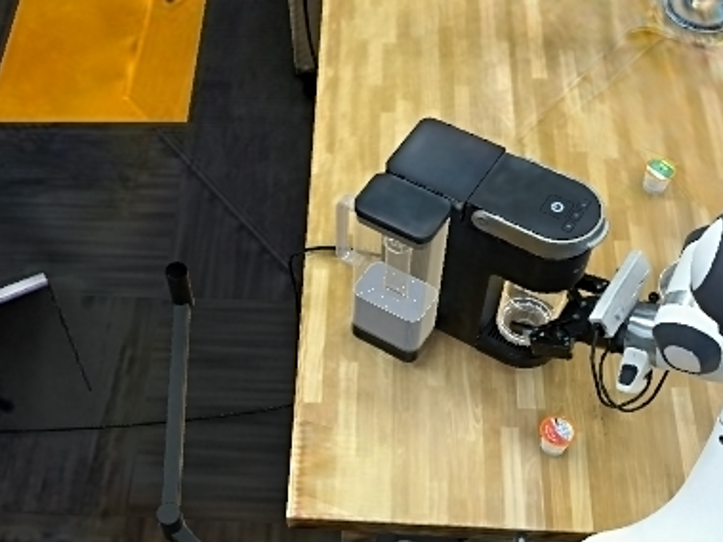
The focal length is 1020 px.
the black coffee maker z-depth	1.33 meters
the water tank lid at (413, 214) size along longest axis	0.12 meters
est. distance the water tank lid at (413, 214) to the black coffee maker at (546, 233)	0.17 meters
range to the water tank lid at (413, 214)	1.36 meters
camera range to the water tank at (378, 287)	1.48 meters
